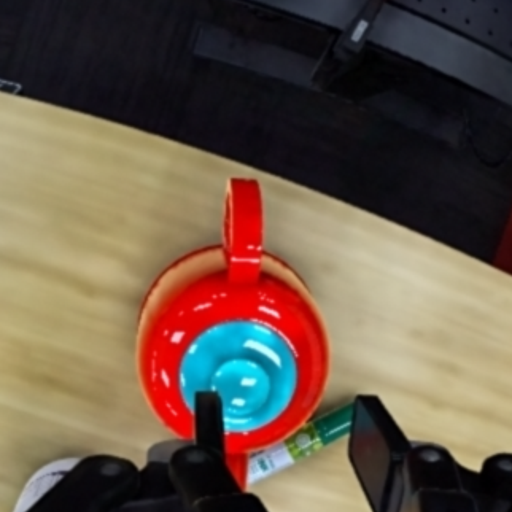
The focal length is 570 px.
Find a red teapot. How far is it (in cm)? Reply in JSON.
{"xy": [228, 279], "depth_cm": 26.3}
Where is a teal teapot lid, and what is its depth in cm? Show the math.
Position in the image: (242, 356)
Opposite edges: (180, 376), (295, 376)
Span in the image = 295 - 180 = 115 px
True span ≈ 5.5 cm
Depth = focal length * true span / span in the image = 570 * 5.5 / 115 = 27.3 cm
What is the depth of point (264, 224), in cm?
33.3
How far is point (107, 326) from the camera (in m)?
0.351
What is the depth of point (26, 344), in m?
0.354
